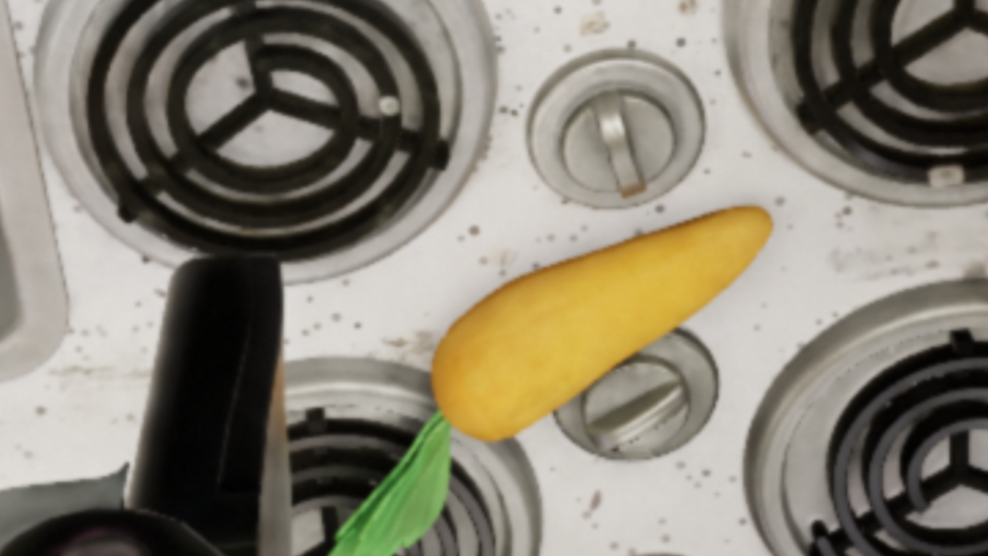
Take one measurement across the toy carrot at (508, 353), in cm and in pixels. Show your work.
Physical size ~ 4.2 cm
Edge pixels: (469, 305), (555, 412)
Size in pixels = sqrt((555 - 469)**2 + (412 - 305)**2) = 137 px
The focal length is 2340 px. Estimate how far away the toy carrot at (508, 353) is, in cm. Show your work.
Distance from the camera = focal length * physical size / size in pixels = 2340 * 4.2 / 137 = 71.7 cm
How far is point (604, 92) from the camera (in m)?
0.684
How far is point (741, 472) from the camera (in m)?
0.758
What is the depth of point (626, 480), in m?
0.758
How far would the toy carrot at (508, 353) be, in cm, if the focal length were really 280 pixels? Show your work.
Distance from the camera = focal length * physical size / size in pixels = 280 * 4.2 / 137 = 8.6 cm
